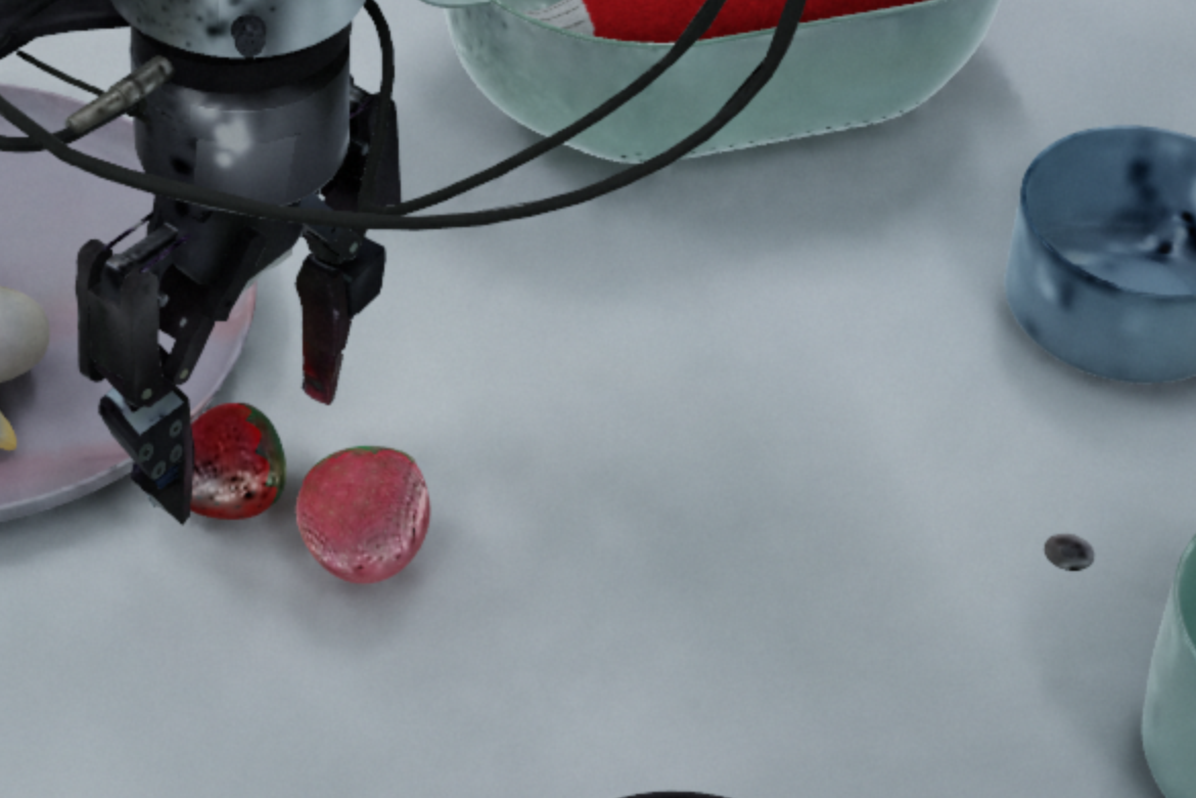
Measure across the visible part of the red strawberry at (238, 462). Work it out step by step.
Real size ≈ 4.5 cm
Edges: (238, 403), (238, 519)
Size in pixels = 519 − 403 = 116 px
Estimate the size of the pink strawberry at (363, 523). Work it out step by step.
Real size ≈ 5.5 cm
Edges: (363, 446), (363, 583)
Size in pixels = 583 − 446 = 137 px
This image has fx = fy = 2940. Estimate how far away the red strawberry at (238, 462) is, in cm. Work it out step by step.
Depth = focal length × real size / size in pixels = 2940 × 4.5 / 116 = 114.1 cm
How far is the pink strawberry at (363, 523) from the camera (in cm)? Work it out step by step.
Depth = focal length × real size / size in pixels = 2940 × 5.5 / 137 = 118.0 cm
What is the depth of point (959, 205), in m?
1.300
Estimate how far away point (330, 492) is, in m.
1.104
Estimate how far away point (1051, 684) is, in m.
1.110
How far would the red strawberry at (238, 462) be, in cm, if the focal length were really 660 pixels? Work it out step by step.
Depth = focal length × real size / size in pixels = 660 × 4.5 / 116 = 25.6 cm
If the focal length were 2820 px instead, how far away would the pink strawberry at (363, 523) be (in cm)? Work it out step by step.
Depth = focal length × real size / size in pixels = 2820 × 5.5 / 137 = 113.2 cm
